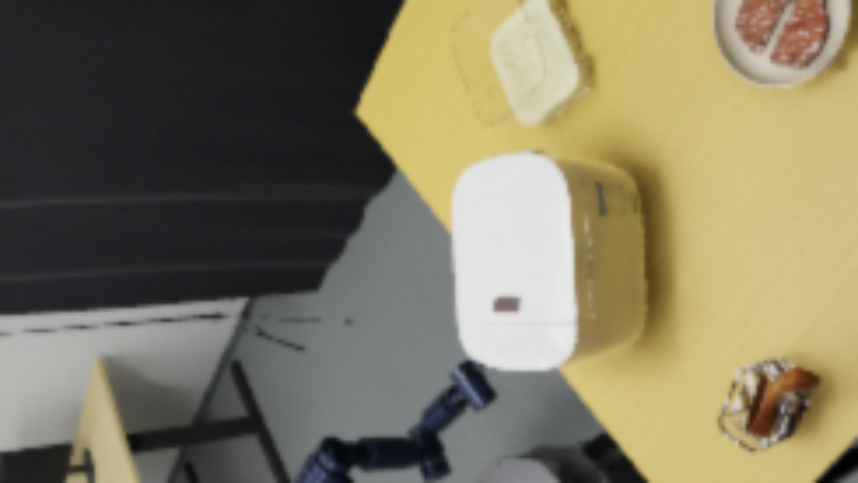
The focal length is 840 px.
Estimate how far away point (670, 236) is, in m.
1.212
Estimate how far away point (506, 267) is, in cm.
117.8
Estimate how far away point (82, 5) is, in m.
1.697
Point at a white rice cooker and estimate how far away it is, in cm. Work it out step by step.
Pixel: (544, 274)
Edge pixels: (548, 154), (548, 367)
Size in pixels = 367 - 154 = 213 px
Actual size ≈ 29.0 cm
Depth = focal length * actual size / size in pixels = 840 * 29.0 / 213 = 114.4 cm
